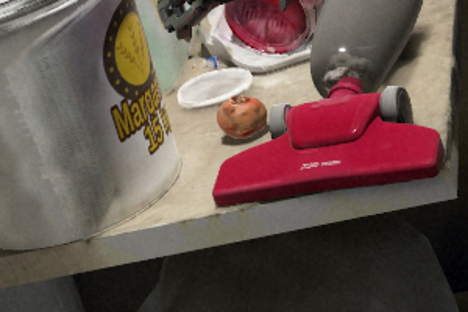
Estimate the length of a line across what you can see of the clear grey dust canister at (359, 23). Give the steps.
Actual span: about 9.8 cm
Edges: (321, 12), (408, 39)
Span in the image = sqrt((408 - 321)^2 + (39 - 12)^2) = 91 px
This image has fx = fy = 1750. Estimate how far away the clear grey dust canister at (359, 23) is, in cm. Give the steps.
Distance = focal length * actual span / span in the image = 1750 * 9.8 / 91 = 188.5 cm
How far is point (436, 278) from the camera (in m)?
1.86
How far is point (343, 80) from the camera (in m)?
1.78
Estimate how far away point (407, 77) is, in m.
1.86
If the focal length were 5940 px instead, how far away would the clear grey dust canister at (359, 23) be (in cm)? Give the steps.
Distance = focal length * actual span / span in the image = 5940 * 9.8 / 91 = 639.7 cm
